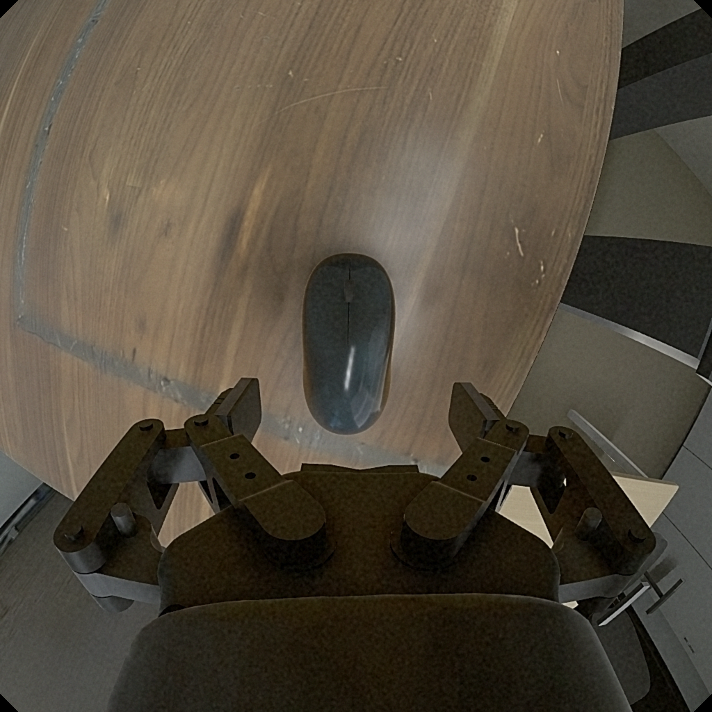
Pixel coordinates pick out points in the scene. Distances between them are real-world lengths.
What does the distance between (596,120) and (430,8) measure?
0.154 meters

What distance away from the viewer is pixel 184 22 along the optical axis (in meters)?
0.144

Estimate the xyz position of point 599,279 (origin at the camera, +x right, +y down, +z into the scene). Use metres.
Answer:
(0.402, -0.127, 0.447)

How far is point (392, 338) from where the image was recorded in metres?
0.205

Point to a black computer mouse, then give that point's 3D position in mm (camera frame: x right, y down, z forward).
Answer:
(341, 329), at (-8, -15, 189)

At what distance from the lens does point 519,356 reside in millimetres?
236

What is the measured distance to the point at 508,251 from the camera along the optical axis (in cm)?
21.1

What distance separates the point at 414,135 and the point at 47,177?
30.5 centimetres

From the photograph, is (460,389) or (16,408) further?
(16,408)

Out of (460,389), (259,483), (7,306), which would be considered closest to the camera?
(259,483)

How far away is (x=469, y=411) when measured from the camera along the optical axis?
4.80 inches

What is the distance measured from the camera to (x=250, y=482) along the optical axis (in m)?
0.067

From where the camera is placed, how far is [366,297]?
0.639ft

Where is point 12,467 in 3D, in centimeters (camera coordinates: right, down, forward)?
(-164.2, 53.3, 94.8)

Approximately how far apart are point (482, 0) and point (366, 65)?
0.406ft

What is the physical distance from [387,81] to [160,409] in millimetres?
299

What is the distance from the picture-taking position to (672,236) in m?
0.992

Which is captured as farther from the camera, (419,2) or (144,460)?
(419,2)
